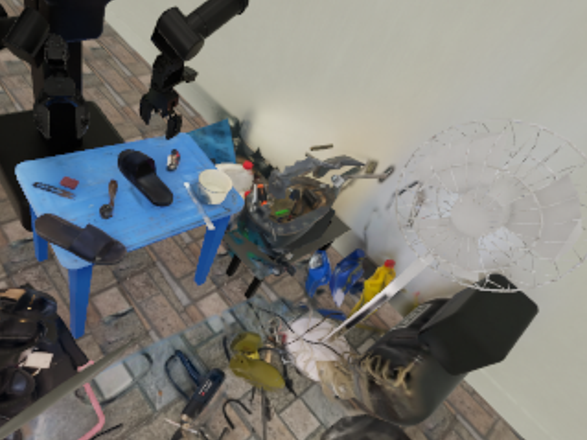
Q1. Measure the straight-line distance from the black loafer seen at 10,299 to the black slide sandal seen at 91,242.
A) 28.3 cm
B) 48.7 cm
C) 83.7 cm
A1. A) 28.3 cm

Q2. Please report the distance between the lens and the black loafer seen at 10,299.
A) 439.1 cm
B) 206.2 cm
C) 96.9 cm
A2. C) 96.9 cm

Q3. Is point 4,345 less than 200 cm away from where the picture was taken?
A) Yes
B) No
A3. A) Yes

